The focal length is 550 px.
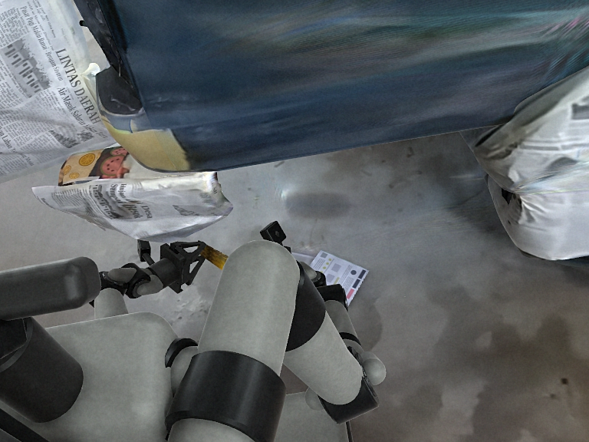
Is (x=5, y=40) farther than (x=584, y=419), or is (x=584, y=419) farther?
(x=584, y=419)

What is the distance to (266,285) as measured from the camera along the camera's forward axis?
0.531 m

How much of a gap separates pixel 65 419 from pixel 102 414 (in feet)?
0.105

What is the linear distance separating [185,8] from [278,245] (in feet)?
0.940

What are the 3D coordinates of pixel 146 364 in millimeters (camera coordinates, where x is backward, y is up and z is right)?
(-478, -125, -129)

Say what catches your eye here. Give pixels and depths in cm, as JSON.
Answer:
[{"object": "crumpled newspaper", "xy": [192, 204], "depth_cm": 89.2}]

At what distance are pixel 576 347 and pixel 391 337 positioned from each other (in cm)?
38.2

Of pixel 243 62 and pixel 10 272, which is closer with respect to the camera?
pixel 10 272

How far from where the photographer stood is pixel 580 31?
2.301ft

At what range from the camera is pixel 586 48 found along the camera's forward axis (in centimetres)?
72.2

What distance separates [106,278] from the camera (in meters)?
1.036

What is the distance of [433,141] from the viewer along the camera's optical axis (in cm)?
163.4

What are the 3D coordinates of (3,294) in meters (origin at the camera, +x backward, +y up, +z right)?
(-0.367, -0.049, -0.196)

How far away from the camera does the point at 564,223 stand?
3.513 feet

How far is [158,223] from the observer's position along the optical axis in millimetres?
929

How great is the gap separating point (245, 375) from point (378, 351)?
828 mm

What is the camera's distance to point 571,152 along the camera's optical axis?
2.691ft

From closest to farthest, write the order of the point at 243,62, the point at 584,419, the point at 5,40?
the point at 243,62 → the point at 5,40 → the point at 584,419
